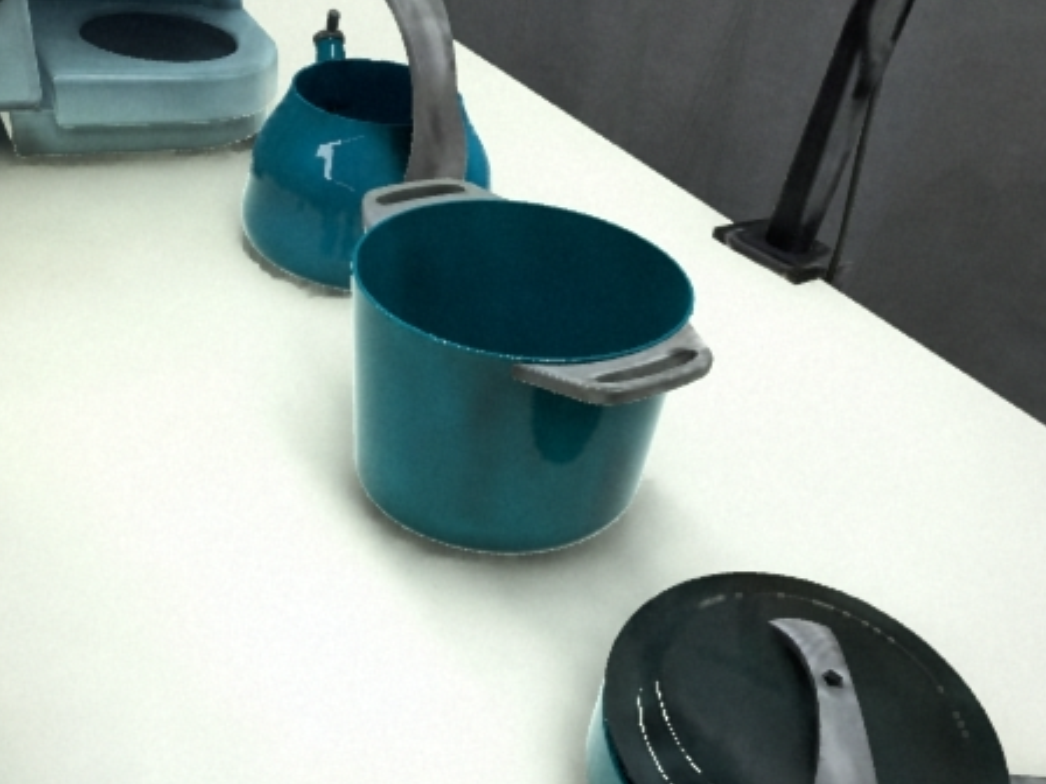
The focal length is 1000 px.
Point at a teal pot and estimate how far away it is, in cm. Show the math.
Position in the image: (491, 444)
Opposite edges: (353, 335), (660, 417)
Span in the image = sqrt((660 - 353)^2 + (417 - 335)^2) = 318 px
Real span: about 10.3 cm
Distance from the camera = focal length * real span / span in the image = 1000 * 10.3 / 318 = 32.4 cm
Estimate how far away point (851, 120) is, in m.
0.52
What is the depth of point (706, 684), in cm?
26.5
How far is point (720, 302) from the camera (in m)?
0.52
